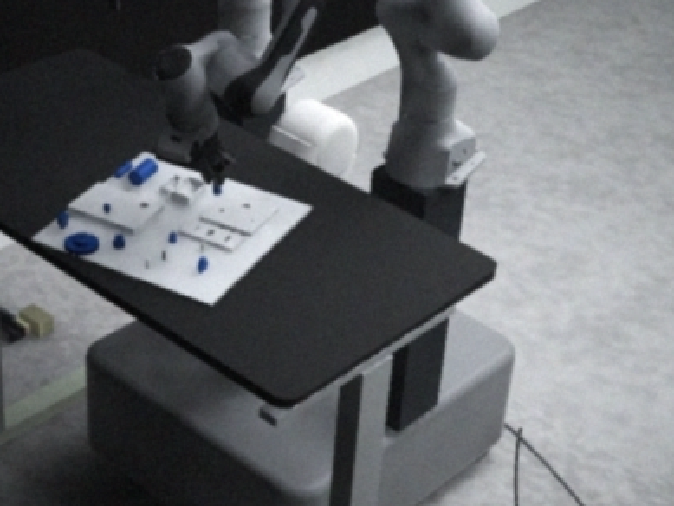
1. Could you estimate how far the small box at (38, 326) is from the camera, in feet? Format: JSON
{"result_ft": 13.6}
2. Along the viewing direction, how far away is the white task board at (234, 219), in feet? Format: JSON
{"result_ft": 9.7}
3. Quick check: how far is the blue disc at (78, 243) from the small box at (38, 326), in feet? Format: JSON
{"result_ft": 4.5}
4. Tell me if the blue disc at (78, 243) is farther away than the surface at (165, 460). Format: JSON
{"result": false}
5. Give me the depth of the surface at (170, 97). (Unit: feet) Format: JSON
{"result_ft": 8.8}
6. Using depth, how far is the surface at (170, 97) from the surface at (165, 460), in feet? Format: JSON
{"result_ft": 3.7}
